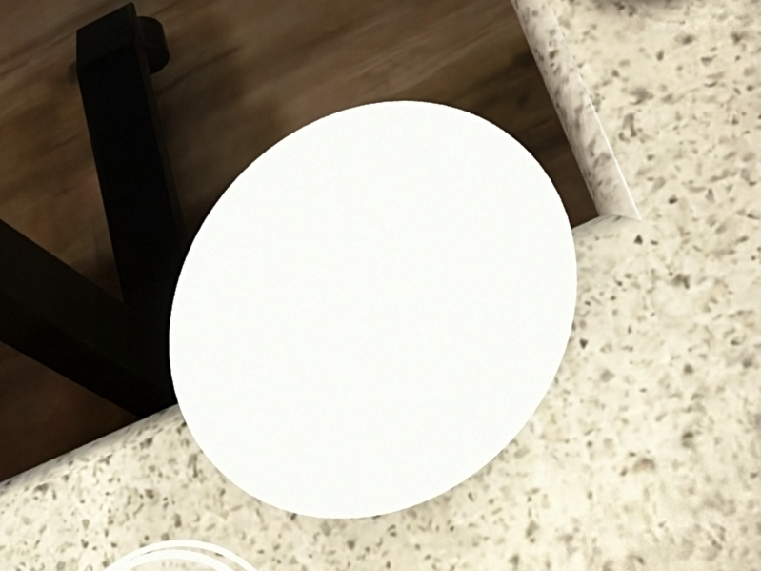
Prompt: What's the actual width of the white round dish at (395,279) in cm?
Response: 12.9

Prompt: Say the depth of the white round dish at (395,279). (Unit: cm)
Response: 47.4

